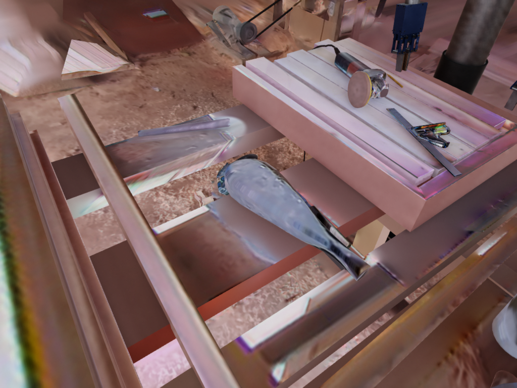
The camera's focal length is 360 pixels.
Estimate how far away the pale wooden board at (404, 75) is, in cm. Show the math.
Real span: about 65.2 cm
Opposite edges: (337, 41), (503, 125)
Span in the image = sqrt((503 - 337)^2 + (125 - 41)^2) = 186 px
Distance from the camera = focal length * real span / span in the image = 360 * 65.2 / 186 = 126.2 cm
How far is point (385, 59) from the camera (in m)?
1.298
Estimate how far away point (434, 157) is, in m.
0.914
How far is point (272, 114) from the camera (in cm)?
114.1
